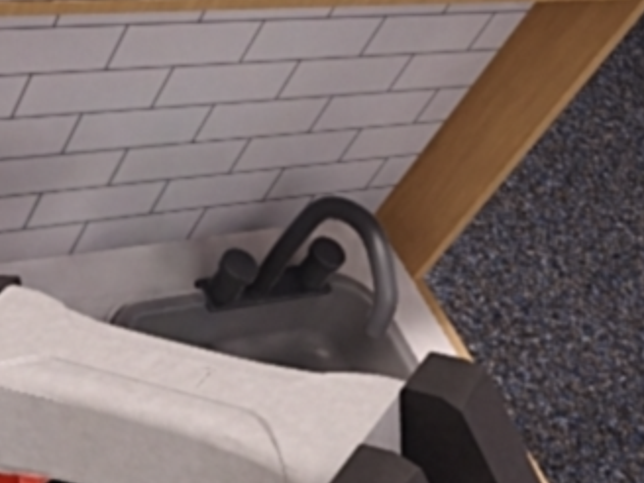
point 519,287 observed depth	85 in
foreground pick, point 305,366 vs point 144,103	point 144,103
point 203,142 depth value	41 in
direct distance point 6,244–point 203,142	6 in
sensor-to-point 6,244 distance	40 in
point 108,297 observed depth	42 in
point 256,207 camera distance	45 in
